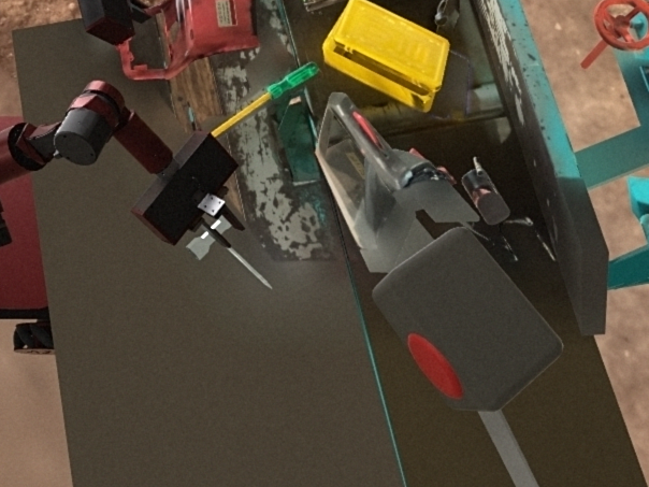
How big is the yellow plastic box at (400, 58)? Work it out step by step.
Real size: about 20.2 cm
Endpoints: (334, 25), (441, 79)
Size in the image = sqrt((441 - 334)^2 + (79 - 25)^2) = 120 px
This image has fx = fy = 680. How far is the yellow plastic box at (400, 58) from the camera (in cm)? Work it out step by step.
Distance = focal length * real size / size in the image = 680 * 20.2 / 120 = 114.5 cm
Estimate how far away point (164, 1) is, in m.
1.14
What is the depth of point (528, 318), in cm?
94.5
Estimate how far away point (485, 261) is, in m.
0.97
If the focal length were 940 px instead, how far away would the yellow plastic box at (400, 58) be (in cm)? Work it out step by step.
Distance = focal length * real size / size in the image = 940 * 20.2 / 120 = 158.2 cm
